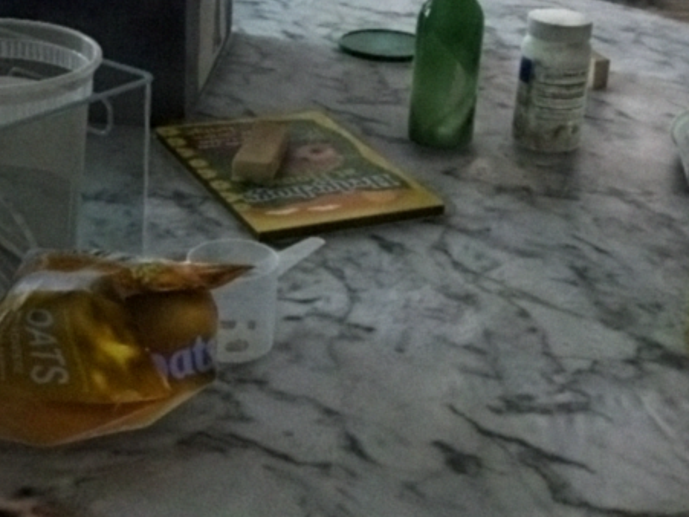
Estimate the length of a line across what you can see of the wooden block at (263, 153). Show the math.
True size ≈ 2.8 cm
Edge pixels: (243, 143), (281, 162)
Size in the image = √((281 − 243)² + (162 − 143)²) = 42 px
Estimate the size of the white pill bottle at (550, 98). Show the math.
True size ≈ 8.0 cm
Edge pixels: (544, 151), (557, 43)
Size in the image = √((557 − 544)² + (151 − 43)²) = 109 px
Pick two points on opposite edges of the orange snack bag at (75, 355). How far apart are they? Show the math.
True size ≈ 8.3 cm
Edge pixels: (67, 441), (87, 249)
Size in the image = √((87 − 67)² + (441 − 249)²) = 193 px
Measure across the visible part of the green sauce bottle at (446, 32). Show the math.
True size ≈ 4.8 cm
Edge pixels: (415, 30), (484, 36)
Size in the image = √((484 − 415)² + (36 − 30)²) = 69 px
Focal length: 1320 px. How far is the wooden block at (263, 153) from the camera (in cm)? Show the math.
Depth = focal length × true size ÷ size in the image = 1320 × 2.8 ÷ 42 = 88.0 cm
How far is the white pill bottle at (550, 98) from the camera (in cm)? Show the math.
Depth = focal length × true size ÷ size in the image = 1320 × 8.0 ÷ 109 = 96.9 cm
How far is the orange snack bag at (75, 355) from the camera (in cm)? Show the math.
Depth = focal length × true size ÷ size in the image = 1320 × 8.3 ÷ 193 = 56.8 cm
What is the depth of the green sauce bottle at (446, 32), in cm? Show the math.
Depth = focal length × true size ÷ size in the image = 1320 × 4.8 ÷ 69 = 91.8 cm
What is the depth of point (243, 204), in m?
0.819
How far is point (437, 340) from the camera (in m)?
0.691
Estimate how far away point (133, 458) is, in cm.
57.6
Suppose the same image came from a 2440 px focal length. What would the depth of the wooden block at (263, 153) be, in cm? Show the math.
Depth = focal length × true size ÷ size in the image = 2440 × 2.8 ÷ 42 = 162.7 cm
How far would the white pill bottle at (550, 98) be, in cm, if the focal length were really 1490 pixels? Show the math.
Depth = focal length × true size ÷ size in the image = 1490 × 8.0 ÷ 109 = 109.4 cm
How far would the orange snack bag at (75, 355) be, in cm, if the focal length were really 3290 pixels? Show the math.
Depth = focal length × true size ÷ size in the image = 3290 × 8.3 ÷ 193 = 141.5 cm
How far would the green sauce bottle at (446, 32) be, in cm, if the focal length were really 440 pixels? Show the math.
Depth = focal length × true size ÷ size in the image = 440 × 4.8 ÷ 69 = 30.6 cm
